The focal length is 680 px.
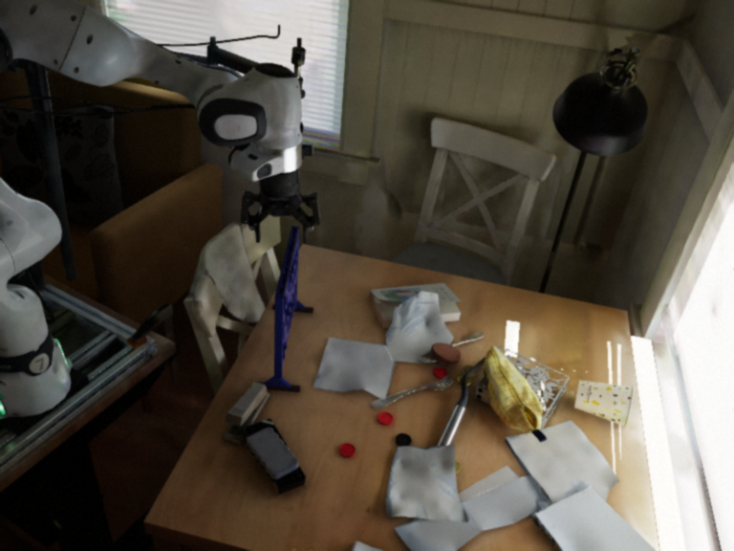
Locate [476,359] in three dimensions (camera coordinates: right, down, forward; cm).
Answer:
(25.4, 19.4, 156.8)

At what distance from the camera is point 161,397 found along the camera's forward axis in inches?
93.03

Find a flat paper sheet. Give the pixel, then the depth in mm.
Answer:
(476,513), 1222 mm

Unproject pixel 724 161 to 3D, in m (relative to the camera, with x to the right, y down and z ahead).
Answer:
(0.756, -0.241, 1.429)

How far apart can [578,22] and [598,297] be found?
3.174 ft

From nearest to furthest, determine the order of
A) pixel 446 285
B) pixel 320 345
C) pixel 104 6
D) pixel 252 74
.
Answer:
pixel 252 74
pixel 320 345
pixel 446 285
pixel 104 6

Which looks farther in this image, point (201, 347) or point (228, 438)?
point (201, 347)

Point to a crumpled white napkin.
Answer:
(405, 328)

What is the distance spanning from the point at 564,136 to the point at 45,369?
3.791 ft

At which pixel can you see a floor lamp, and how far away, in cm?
(618, 112), 141.1 cm

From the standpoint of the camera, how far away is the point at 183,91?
119.7 centimetres

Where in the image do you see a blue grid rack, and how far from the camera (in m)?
(283, 301), 1.301 m

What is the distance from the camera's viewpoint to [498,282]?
2269 millimetres

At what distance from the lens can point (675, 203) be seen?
1.756m

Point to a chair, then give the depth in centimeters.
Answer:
[467,139], 224.7 centimeters

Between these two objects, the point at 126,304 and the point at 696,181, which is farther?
the point at 126,304

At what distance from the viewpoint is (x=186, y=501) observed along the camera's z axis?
47.21 inches

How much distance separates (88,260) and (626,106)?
1684 mm

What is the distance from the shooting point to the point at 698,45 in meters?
1.846

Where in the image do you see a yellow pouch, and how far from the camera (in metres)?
(512, 406), 1.376 metres

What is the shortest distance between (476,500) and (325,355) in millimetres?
463

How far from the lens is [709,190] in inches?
57.96

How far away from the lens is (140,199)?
243.8 centimetres
